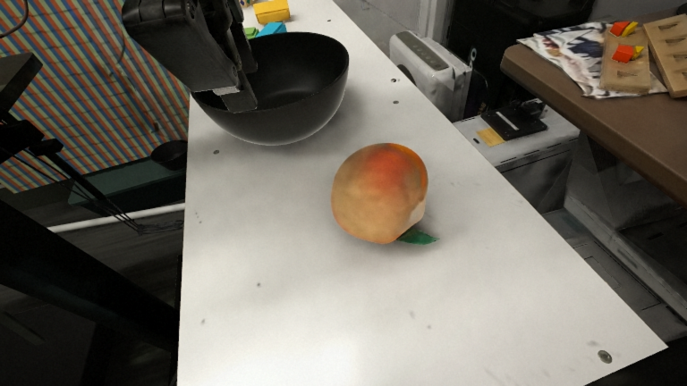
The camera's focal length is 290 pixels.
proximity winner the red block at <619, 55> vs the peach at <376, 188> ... the peach
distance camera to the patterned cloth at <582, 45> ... 0.549 m
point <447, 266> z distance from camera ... 0.223 m
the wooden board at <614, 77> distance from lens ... 0.457 m
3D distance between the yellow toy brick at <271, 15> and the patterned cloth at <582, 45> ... 0.587 m
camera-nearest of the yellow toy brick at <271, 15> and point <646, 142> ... point <646, 142>
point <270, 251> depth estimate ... 0.246 m
